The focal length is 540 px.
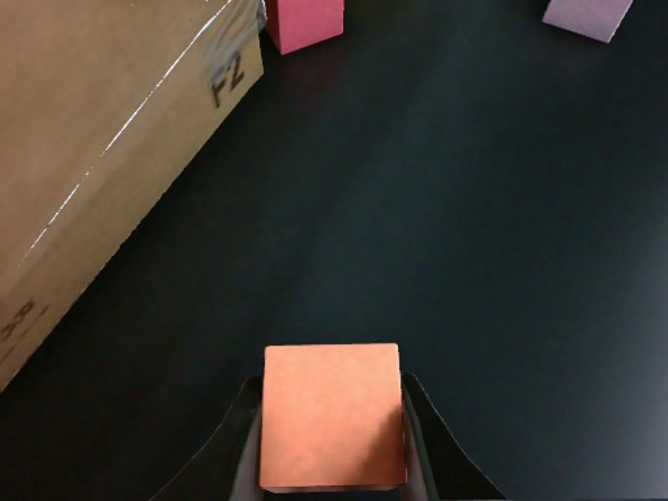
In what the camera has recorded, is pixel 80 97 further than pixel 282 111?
No

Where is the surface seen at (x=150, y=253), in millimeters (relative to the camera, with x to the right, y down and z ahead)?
(-75, 1, 220)

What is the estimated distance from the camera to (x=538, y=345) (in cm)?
20.6

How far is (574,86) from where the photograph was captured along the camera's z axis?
0.263 meters

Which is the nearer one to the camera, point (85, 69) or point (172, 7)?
point (85, 69)

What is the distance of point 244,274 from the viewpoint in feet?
0.711

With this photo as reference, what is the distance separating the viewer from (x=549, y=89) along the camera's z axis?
0.859 ft

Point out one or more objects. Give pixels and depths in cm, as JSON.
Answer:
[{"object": "orange cube", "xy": [339, 406], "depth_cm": 13.5}]

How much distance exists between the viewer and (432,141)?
247 mm

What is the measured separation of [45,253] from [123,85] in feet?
0.200

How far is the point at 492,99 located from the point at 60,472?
238 millimetres

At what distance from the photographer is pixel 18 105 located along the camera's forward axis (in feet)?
0.449

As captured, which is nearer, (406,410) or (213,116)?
(406,410)

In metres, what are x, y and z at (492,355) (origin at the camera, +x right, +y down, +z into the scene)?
(0.060, 0.040, 0.204)

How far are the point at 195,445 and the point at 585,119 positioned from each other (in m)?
0.222

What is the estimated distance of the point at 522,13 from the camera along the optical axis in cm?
28.4

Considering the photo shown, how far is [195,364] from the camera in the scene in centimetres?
20.1

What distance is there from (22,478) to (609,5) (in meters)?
0.317
